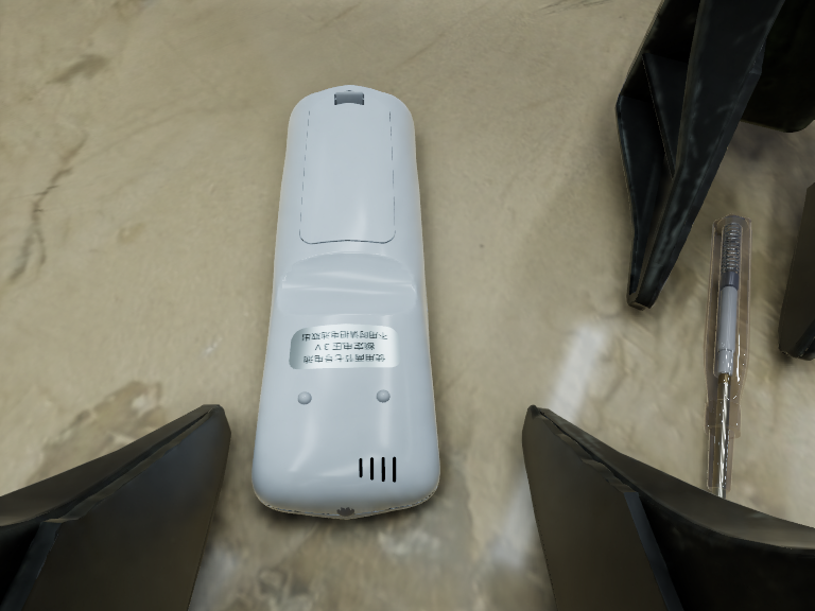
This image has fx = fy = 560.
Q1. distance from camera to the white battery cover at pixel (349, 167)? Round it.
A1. 17 centimeters

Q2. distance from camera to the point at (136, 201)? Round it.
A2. 19 centimeters

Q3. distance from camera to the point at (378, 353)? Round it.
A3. 14 centimeters

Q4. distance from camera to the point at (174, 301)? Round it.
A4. 17 centimeters

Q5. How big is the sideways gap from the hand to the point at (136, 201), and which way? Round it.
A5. left by 8 centimeters

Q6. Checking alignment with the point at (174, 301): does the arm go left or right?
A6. left

